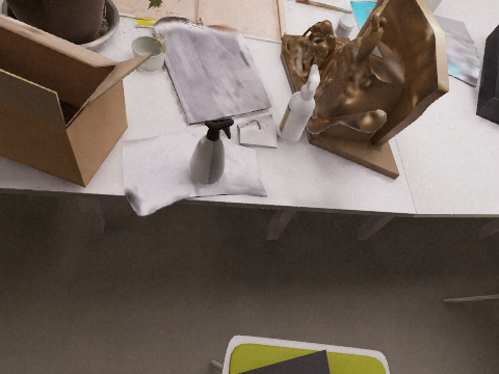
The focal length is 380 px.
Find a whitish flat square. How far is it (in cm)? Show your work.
Pixel: (248, 136)
Endpoints: (255, 118), (258, 147)
Size in pixels = √((258 − 255)² + (147 − 118)²) = 29 px
Physical size ≈ 8.0 cm
Distance = focal length × physical size ÷ size in pixels = 380 × 8.0 ÷ 29 = 104.8 cm
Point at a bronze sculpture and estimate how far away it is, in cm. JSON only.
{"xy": [361, 106], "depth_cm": 99.4}
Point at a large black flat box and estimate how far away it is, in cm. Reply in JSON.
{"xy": [497, 104], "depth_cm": 134.4}
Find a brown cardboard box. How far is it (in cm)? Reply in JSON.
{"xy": [61, 99], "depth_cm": 92.5}
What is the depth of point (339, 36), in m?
1.39
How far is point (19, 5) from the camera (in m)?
0.88
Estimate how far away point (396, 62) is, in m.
1.00
